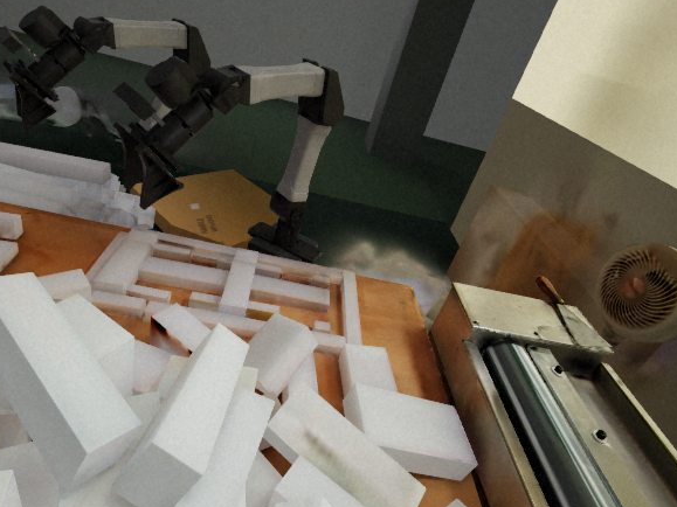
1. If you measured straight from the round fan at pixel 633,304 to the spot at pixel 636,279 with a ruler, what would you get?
Around 6.8 centimeters.
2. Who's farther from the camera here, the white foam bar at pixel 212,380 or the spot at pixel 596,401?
The spot at pixel 596,401.
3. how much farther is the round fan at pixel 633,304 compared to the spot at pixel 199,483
Around 79.5 centimeters.
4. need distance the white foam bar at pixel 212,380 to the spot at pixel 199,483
Around 9.1 centimeters.
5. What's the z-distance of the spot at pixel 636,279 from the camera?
Around 114.9 centimeters.
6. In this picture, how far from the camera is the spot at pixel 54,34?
Around 82.3 centimeters.
